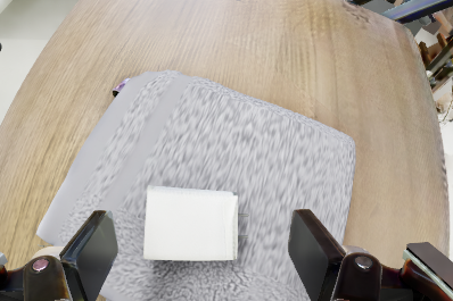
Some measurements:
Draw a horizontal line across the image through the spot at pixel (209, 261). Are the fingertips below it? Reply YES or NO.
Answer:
NO.
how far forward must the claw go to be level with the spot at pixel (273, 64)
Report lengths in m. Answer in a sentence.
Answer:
In the gripper's forward direction, the gap from the tips to the spot at pixel (273, 64) measures 0.140 m.
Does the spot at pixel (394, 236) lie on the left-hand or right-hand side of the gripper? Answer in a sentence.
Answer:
To grasp the spot at pixel (394, 236), the jaws have to slide right.
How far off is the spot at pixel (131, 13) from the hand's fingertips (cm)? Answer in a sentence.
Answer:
The gap between the jaw tips and the spot at pixel (131, 13) is about 24.9 cm.
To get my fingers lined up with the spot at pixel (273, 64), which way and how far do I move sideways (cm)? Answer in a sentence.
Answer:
Lining my fingers up with the spot at pixel (273, 64) takes a sideways move of 6.6 cm to the right.
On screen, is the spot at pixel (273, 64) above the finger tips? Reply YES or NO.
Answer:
YES.
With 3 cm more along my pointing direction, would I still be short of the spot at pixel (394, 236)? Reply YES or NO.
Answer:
YES
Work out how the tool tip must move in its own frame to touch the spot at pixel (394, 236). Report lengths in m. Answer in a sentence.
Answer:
Measured from the fingertips in the end effector's frame, the spot at pixel (394, 236) lies 0.158 m to the right, 0.047 m down and 0.047 m forward.
